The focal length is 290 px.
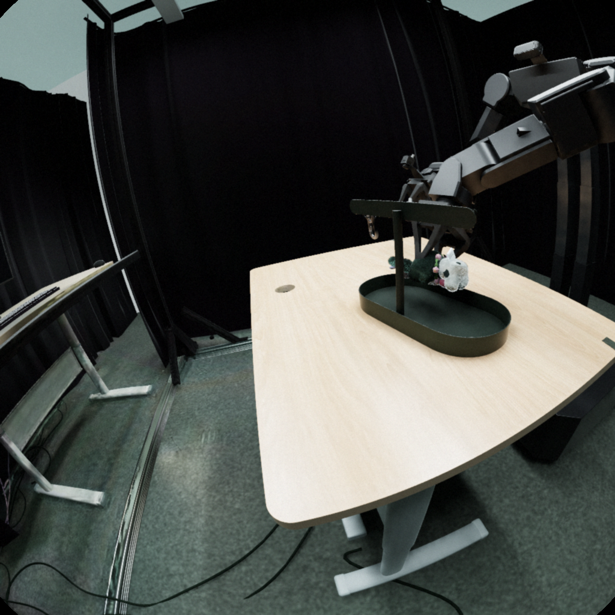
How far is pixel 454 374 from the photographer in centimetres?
32.3

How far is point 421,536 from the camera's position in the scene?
59.6 centimetres

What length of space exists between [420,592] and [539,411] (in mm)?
641

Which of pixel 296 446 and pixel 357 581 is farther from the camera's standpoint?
pixel 357 581

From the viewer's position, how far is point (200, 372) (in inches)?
62.40

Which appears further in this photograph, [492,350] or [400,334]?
[400,334]

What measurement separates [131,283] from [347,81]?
6.073 feet

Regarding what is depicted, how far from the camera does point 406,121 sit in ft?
5.01

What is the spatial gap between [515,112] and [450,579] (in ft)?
4.58

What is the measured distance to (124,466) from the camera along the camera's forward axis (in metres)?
0.96

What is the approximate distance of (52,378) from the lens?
1.06m

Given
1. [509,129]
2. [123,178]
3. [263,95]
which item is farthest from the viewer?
[263,95]

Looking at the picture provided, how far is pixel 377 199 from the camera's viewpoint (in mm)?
1790

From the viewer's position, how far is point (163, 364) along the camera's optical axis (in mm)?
1650

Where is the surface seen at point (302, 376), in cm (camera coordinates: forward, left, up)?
(38.0, 0.7, -9.1)

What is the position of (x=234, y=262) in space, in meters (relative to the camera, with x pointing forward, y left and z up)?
(1.839, 0.475, 0.295)

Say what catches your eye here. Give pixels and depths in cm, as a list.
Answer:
- dark green peg stand (414, 305): 50.1 cm

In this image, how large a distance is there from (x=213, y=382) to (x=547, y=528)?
159.0 cm
